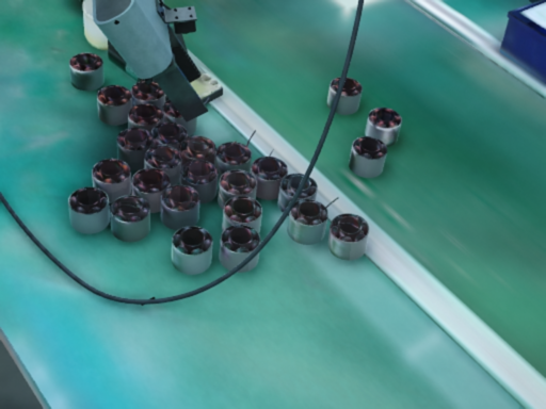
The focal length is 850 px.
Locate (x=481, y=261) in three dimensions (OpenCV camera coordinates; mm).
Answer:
(246, 67, 999)

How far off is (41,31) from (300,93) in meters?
0.394

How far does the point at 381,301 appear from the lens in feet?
3.084

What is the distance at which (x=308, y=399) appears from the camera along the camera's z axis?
84.1cm

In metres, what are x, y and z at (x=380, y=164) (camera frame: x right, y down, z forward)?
(0.136, -0.051, 1.074)

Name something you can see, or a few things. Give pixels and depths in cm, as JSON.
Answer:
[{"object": "stator", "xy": [110, 107], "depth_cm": 108.8}]

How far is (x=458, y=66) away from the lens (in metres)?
1.285

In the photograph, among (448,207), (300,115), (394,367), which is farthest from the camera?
(300,115)

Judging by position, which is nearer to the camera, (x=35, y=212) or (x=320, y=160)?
(x=35, y=212)

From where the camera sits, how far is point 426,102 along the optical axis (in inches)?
47.70

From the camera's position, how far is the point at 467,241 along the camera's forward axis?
1021 mm

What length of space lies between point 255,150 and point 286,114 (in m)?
0.091

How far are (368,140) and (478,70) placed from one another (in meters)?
0.298

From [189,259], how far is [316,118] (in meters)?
0.333

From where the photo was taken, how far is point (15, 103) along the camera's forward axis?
3.685ft

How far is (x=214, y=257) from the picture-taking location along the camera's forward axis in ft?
3.162

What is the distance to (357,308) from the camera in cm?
93.0

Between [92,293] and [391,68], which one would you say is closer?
[92,293]
